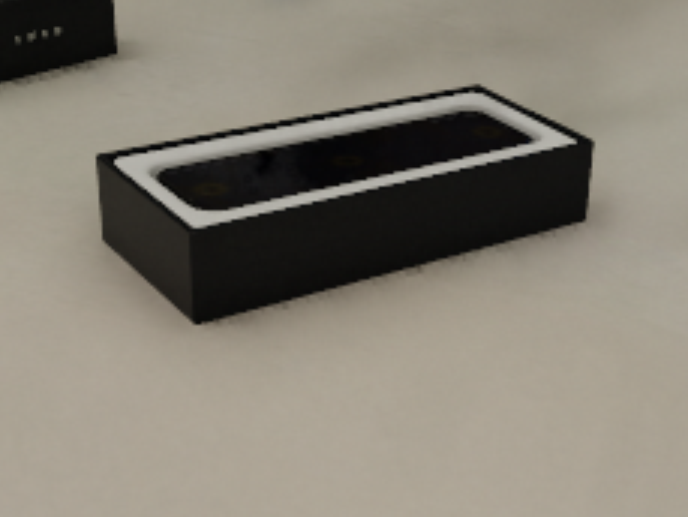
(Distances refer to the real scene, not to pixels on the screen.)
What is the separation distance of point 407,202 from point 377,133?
0.036m

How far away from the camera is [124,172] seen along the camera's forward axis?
0.291 meters

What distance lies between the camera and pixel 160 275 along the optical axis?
0.283m

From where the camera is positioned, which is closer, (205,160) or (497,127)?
(205,160)

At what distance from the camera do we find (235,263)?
27.3cm

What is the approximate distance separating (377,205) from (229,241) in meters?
0.034

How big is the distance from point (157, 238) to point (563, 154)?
0.095 m

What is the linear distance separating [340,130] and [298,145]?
13mm

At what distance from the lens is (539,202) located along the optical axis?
0.311m

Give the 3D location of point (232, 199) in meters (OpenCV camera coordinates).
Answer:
(-0.023, -0.012, 0.285)

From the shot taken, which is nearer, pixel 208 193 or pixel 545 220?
pixel 208 193

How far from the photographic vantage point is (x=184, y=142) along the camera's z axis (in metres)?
0.309

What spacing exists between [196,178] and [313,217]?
3.1 centimetres

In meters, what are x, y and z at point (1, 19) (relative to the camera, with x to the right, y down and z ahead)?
(-0.096, -0.067, 0.396)

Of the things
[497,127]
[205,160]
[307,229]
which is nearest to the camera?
[307,229]

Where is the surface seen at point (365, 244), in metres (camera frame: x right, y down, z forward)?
(0.005, -0.003, 0.289)

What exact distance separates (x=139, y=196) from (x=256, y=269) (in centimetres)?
2.9

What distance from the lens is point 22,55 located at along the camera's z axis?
40.5 centimetres

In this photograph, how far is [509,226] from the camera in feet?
1.014

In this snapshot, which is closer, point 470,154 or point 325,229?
point 325,229

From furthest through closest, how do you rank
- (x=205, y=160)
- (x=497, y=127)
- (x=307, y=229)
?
(x=497, y=127), (x=205, y=160), (x=307, y=229)

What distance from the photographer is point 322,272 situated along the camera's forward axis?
28.5 cm

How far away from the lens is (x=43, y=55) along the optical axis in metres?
0.410
